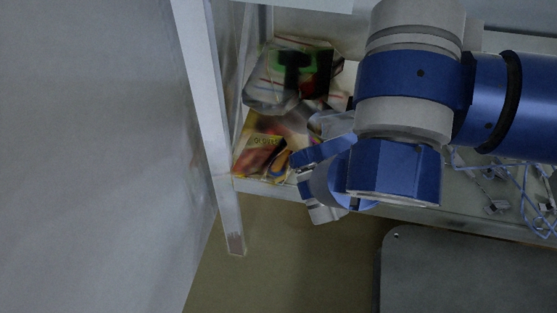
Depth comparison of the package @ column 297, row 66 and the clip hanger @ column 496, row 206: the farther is the package.
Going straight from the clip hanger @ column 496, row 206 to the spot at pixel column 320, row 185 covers twenty-one inches.
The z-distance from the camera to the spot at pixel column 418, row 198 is ten inches.
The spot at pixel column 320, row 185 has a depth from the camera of sixteen inches.
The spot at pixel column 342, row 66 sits forty-one inches from the camera.
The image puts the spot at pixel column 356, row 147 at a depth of eleven inches.
